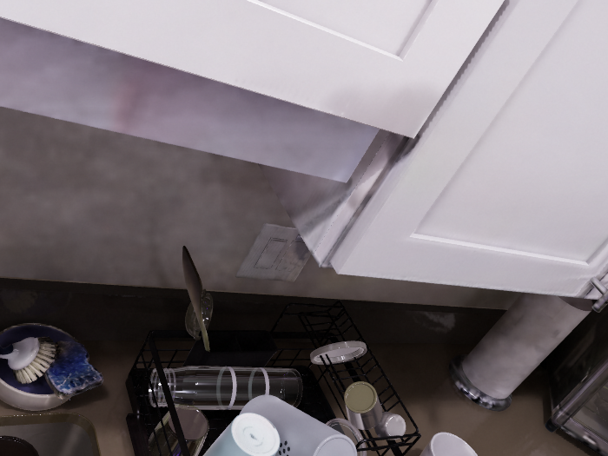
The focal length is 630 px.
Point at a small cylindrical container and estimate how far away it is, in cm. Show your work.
Pixel: (356, 398)
Endpoints: (346, 411), (378, 400)
Apparent span = √((378 − 346)² + (411 − 400)²) = 34 px
Real span ≈ 4.4 cm
Depth = focal length × real span / apparent span = 630 × 4.4 / 34 = 81.5 cm
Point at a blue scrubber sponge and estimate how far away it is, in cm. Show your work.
Pixel: (67, 376)
Endpoints: (47, 383), (89, 356)
Apparent span = √((89 − 47)² + (383 − 356)²) = 50 px
Real span ≈ 6.5 cm
Depth = focal length × real span / apparent span = 630 × 6.5 / 50 = 81.9 cm
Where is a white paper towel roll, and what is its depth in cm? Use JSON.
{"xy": [529, 317], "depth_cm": 126.1}
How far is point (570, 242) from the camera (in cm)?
76.9
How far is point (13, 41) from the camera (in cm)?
38.8
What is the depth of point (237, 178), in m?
0.92
